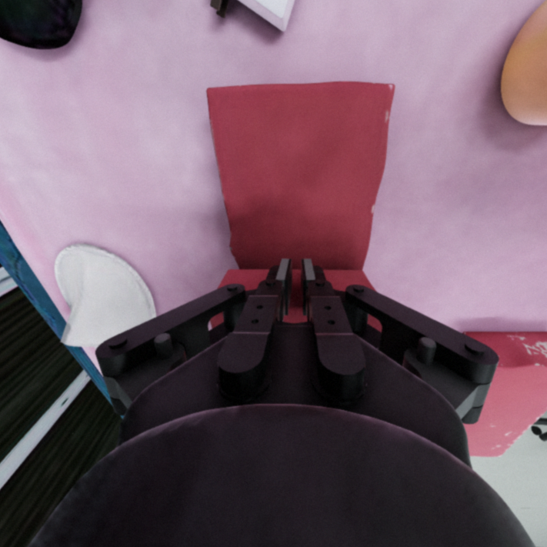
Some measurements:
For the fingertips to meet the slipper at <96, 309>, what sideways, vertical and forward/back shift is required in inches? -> 9.6 to the left, then 3.5 down, then 3.7 forward
